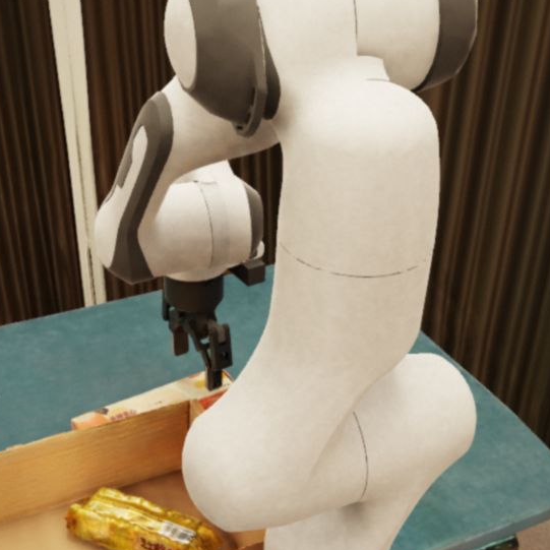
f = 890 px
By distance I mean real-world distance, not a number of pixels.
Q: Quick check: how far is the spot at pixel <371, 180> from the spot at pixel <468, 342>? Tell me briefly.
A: 148.9 cm
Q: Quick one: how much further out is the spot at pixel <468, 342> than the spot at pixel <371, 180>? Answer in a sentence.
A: The spot at pixel <468, 342> is farther by 142.7 cm.
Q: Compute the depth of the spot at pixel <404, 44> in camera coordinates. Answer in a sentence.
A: The depth is 60.0 cm.
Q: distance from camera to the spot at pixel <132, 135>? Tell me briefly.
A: Approximately 84.6 cm.
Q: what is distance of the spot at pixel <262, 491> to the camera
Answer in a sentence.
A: Its depth is about 65.8 cm.
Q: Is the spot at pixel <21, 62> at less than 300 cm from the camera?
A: yes
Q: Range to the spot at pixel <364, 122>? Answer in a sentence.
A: The depth is 55.1 cm.
